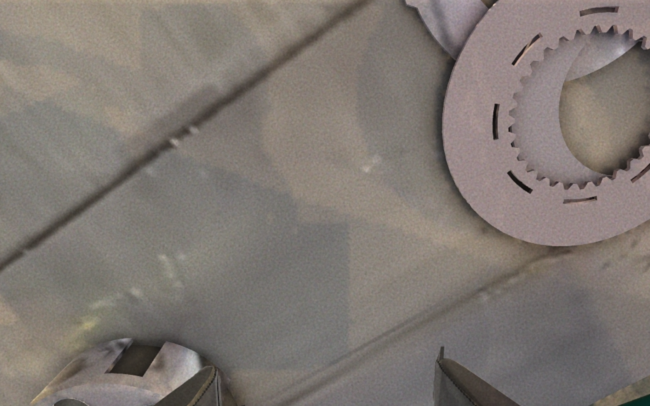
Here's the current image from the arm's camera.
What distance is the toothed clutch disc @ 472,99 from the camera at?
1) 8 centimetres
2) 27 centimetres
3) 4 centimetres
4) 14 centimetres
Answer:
4
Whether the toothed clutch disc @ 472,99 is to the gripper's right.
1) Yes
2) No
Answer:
1
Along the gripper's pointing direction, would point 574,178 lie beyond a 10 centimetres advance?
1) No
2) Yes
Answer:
1
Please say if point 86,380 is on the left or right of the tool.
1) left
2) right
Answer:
1
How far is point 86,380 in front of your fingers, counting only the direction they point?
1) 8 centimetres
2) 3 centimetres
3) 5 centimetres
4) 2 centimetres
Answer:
3
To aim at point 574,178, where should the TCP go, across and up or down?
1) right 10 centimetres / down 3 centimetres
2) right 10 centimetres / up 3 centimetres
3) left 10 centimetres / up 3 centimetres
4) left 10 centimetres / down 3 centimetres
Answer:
2
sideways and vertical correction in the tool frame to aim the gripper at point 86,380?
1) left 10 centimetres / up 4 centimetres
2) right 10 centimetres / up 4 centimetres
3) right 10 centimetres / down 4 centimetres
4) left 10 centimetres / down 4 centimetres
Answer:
4
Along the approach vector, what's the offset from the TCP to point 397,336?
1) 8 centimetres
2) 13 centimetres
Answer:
1
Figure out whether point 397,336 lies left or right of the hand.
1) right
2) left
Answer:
1
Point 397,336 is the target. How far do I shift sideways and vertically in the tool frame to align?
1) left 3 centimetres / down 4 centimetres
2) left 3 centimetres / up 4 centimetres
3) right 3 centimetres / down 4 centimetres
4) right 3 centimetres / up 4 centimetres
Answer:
3
